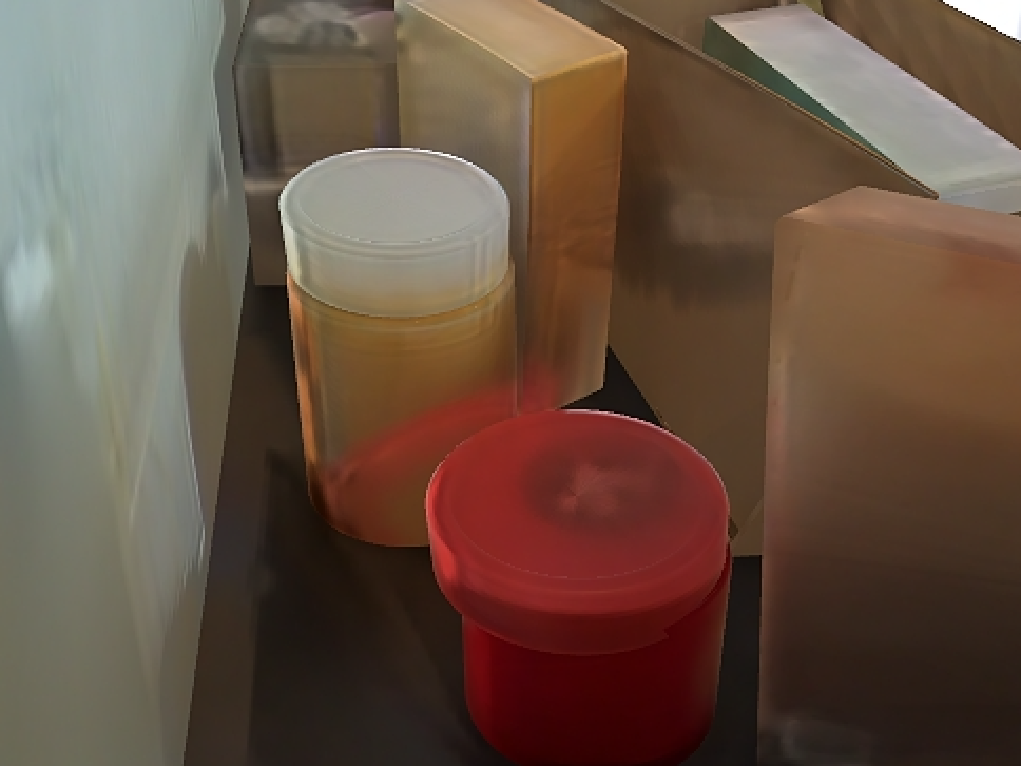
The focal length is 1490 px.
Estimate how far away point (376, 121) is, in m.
0.596
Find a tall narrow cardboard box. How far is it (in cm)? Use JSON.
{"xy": [906, 587], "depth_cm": 38.1}
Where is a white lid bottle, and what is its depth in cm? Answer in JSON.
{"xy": [353, 418], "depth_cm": 47.1}
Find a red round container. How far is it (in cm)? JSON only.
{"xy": [547, 720], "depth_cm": 40.2}
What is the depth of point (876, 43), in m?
0.556
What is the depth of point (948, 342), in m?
0.345
